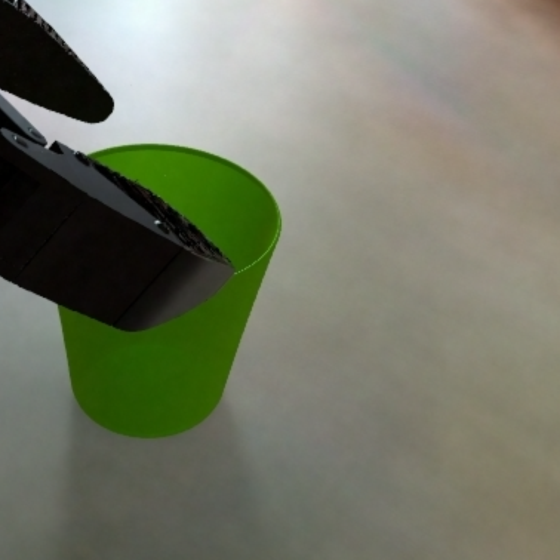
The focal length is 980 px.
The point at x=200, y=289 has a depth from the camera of 265mm.
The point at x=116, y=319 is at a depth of 239mm.
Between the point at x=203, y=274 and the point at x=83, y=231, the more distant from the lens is the point at x=203, y=274.
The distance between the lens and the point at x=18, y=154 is 205mm.
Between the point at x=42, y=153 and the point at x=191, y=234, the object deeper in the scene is the point at x=191, y=234.
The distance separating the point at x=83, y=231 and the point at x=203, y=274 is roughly 43mm.
